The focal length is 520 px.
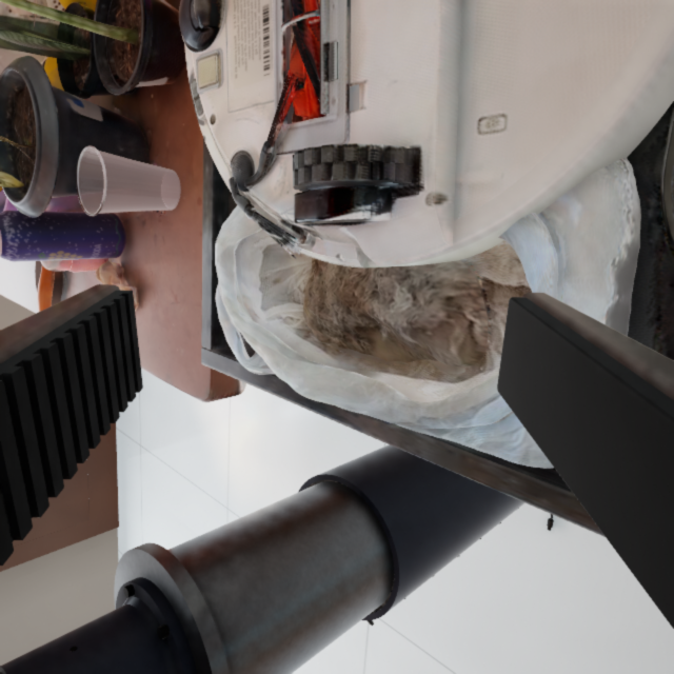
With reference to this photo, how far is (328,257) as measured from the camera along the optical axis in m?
0.333

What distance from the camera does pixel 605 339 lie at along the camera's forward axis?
75mm

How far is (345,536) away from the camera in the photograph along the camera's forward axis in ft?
1.816

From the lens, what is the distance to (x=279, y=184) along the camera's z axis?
0.338 metres

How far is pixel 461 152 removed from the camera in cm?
27.2

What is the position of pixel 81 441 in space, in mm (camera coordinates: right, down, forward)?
(-39, 16, 78)

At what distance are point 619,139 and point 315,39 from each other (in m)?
0.180

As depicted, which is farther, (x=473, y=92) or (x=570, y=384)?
(x=473, y=92)

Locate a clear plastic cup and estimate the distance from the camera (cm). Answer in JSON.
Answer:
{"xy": [110, 193], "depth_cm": 58.0}

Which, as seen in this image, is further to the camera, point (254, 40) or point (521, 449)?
point (254, 40)

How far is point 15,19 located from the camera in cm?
70.6

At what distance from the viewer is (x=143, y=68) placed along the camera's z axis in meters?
0.568

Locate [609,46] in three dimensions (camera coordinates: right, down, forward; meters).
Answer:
(0.118, -0.125, 0.224)

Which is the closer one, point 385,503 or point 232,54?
point 232,54

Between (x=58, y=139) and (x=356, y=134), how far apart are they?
1.433 feet

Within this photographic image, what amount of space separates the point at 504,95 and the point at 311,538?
1.446ft

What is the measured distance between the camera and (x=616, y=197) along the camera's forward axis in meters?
0.254

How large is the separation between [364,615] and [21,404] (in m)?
0.593
